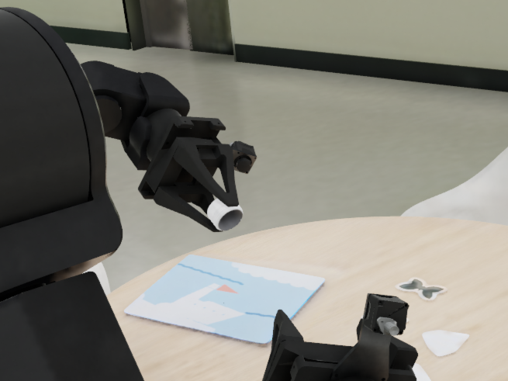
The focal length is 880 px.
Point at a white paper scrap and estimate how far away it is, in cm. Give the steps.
Position in the image: (443, 340)
Edges: (425, 342), (463, 342)
Apparent size = 463 - 425 = 38 px
Physical size ~ 5.0 cm
Distance from the camera = focal length * physical size / apparent size = 880 * 5.0 / 38 = 115.8 cm
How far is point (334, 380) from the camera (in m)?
0.687
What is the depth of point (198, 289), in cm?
136.0
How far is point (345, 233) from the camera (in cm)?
150.6
